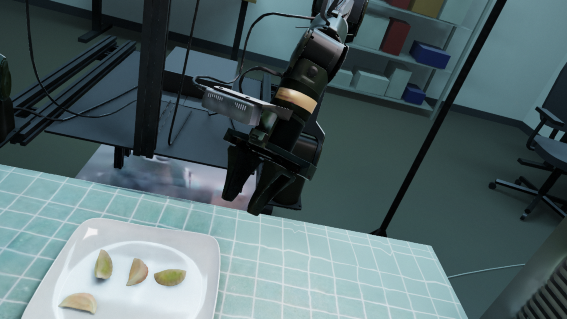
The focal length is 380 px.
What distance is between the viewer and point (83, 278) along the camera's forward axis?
1.792 ft

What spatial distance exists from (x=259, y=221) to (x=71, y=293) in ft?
1.139

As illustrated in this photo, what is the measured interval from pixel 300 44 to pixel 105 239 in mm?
433

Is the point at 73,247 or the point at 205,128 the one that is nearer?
the point at 73,247

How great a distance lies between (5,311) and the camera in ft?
1.594

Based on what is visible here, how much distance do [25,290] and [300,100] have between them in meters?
0.452

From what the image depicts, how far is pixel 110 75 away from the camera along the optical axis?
1.191m

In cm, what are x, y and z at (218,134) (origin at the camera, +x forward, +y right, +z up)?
(104.9, -17.9, 6.8)

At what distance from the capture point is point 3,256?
0.548 metres

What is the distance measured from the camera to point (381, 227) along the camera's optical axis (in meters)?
1.451

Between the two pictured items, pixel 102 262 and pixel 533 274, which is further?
pixel 533 274

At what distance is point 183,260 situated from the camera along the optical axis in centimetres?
62.0

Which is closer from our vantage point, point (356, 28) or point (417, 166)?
point (356, 28)

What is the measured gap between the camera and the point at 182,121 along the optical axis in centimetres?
106.2

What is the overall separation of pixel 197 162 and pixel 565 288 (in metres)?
0.754

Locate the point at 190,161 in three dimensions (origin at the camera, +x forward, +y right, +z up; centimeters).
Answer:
(91.1, -22.3, -0.5)

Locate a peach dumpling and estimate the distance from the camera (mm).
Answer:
(89,300), 508 mm

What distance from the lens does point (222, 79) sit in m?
1.213
